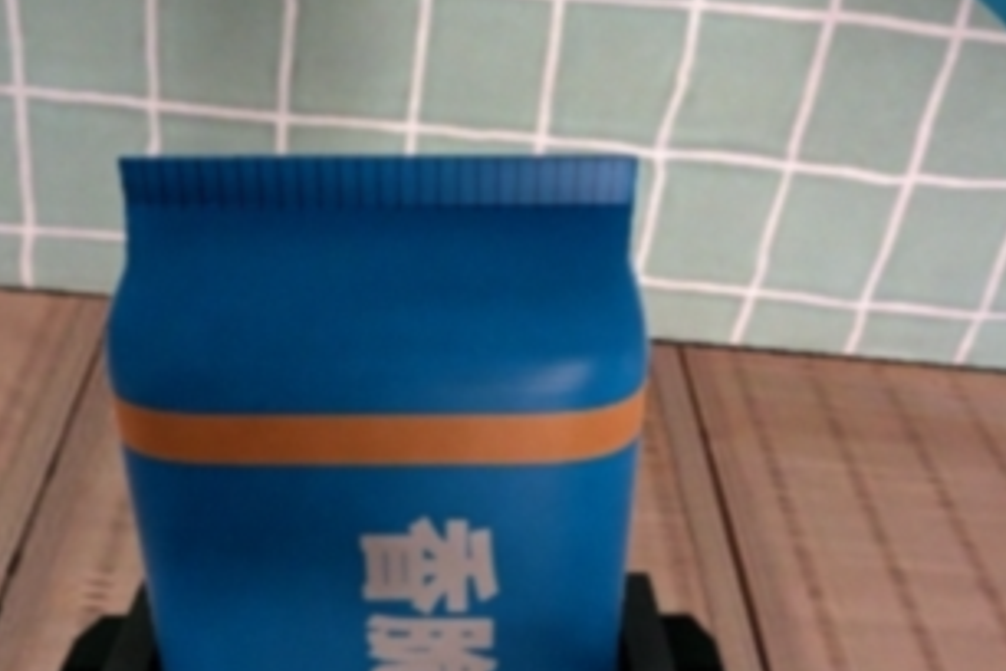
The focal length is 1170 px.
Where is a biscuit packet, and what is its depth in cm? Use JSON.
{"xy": [396, 475], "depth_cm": 11.1}
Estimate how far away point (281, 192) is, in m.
0.116
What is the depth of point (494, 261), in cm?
11.1
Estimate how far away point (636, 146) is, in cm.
35.7
